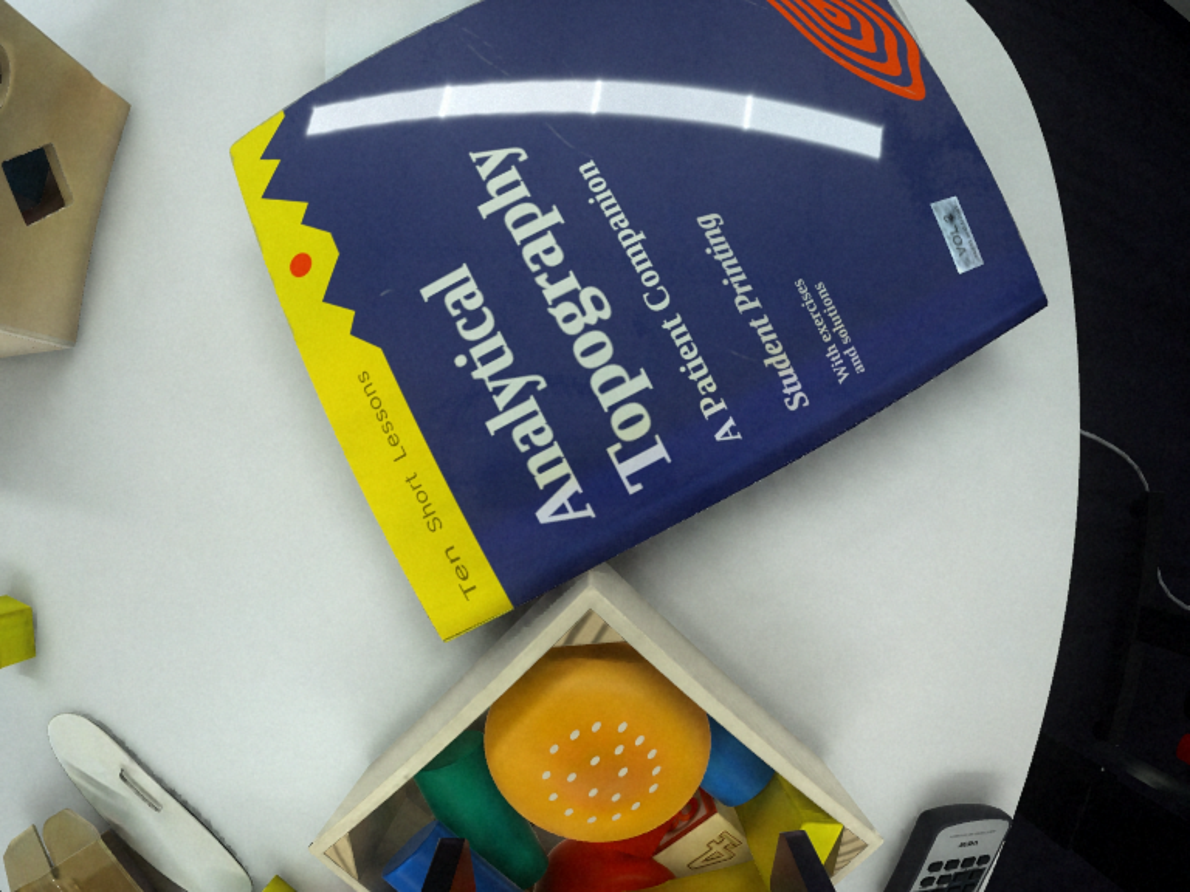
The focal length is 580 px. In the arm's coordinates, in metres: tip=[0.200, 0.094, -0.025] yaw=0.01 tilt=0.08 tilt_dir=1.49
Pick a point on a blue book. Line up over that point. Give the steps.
Blue book: at (584, 171)
Where the gripper would land: (617, 796)
Gap right in the picture ≈ -0.010 m
Gap up in the picture ≈ 0.184 m
Picture right, in the arm's axes = (cos(yaw), sin(yaw)) = (cos(0.01), sin(0.01)) = (1.000, 0.010)
Picture up, in the arm's axes = (-sin(yaw), cos(yaw)) = (-0.010, 1.000)
Move = gap right · picture right + gap up · picture up = -0.010 · (1.000, 0.010) + 0.184 · (-0.010, 1.000) = (-0.012, 0.184) m
Target = tip + move = (0.200, 0.094) + (-0.012, 0.184) = (0.188, 0.278) m
Length of the move = √((-0.012)² + 0.184²) = 0.184 m
Lined up before moving (within 0.02 m)? 0.184 ≥ 0.02, so no
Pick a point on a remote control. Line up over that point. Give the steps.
Remote control: at (958, 854)
Where the gripper would land: (617, 796)
Gap right in the picture ≈ 0.155 m
Gap up in the picture ≈ -0.078 m
Picture right, in the arm's axes = (cos(yaw), sin(yaw)) = (cos(0.01), sin(0.01)) = (1.000, 0.010)
Picture up, in the arm's axes = (-sin(yaw), cos(yaw)) = (-0.010, 1.000)
Move = gap right · picture right + gap up · picture up = 0.155 · (1.000, 0.010) + (-0.078) · (-0.010, 1.000) = (0.156, -0.076) m
Target = tip + move = (0.200, 0.094) + (0.156, -0.076) = (0.356, 0.018) m
Length of the move = √(0.156² + (-0.076)²) = 0.174 m
Lined up before moving (within 0.02 m)? 0.174 ≥ 0.02, so no
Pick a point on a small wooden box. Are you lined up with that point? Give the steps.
Small wooden box: at (589, 603)
Where the gripper would land: (617, 796)
Gap right in the picture ≈ -0.008 m
Gap up in the picture ≈ 0.063 m
Picture right, in the arm's axes = (cos(yaw), sin(yaw)) = (cos(0.01), sin(0.01)) = (1.000, 0.010)
Picture up, in the arm's axes = (-sin(yaw), cos(yaw)) = (-0.010, 1.000)
Move = gap right · picture right + gap up · picture up = -0.008 · (1.000, 0.010) + 0.063 · (-0.010, 1.000) = (-0.009, 0.063) m
Target = tip + move = (0.200, 0.094) + (-0.009, 0.063) = (0.191, 0.157) m
Length of the move = √((-0.009)² + 0.063²) = 0.064 m
Lined up (within 0.02 m)? 0.064 ≥ 0.02, so no
